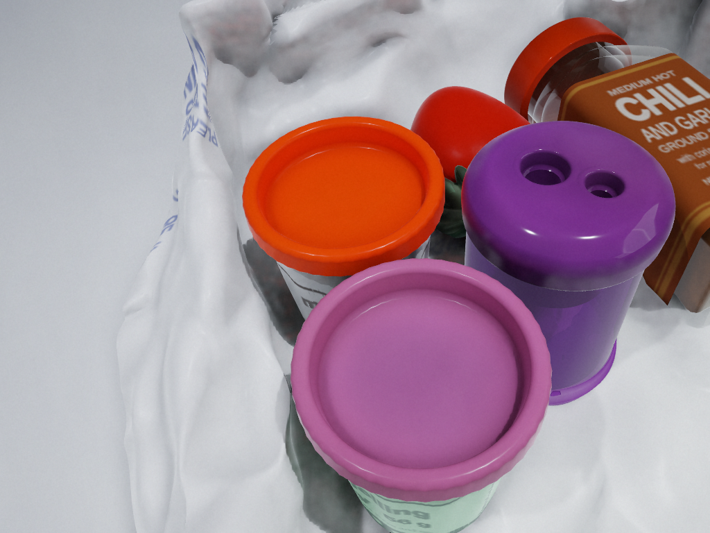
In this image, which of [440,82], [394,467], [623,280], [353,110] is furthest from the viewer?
[440,82]

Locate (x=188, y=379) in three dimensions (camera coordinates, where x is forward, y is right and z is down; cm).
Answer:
(14.4, -3.9, 2.6)

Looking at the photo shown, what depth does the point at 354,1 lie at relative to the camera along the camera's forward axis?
0.655 ft

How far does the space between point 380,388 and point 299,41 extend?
0.395 ft

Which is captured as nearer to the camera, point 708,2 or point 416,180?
point 416,180

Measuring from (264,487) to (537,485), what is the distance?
7.0 centimetres

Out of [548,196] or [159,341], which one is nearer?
[548,196]

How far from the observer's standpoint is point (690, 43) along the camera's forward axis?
0.23 meters

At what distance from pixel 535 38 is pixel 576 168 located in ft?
0.32

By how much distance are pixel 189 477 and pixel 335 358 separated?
0.04m

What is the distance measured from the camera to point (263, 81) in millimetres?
205

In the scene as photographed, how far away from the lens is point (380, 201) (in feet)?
0.52

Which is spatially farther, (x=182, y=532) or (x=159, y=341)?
(x=159, y=341)

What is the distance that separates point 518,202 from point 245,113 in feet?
0.36

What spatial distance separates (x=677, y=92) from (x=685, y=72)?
0.43 inches

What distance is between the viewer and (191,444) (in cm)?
13.5

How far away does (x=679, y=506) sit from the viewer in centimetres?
14.7

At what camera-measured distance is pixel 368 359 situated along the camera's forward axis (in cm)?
12.9

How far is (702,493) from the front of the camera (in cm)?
14.9

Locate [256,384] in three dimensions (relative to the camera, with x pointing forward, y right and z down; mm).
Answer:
(155, -25, 30)

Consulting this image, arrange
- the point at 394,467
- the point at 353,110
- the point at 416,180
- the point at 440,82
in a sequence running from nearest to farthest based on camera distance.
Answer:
1. the point at 394,467
2. the point at 416,180
3. the point at 353,110
4. the point at 440,82

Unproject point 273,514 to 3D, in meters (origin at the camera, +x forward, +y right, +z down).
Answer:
(0.124, -0.016, 0.049)

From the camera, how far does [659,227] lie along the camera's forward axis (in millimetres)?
127
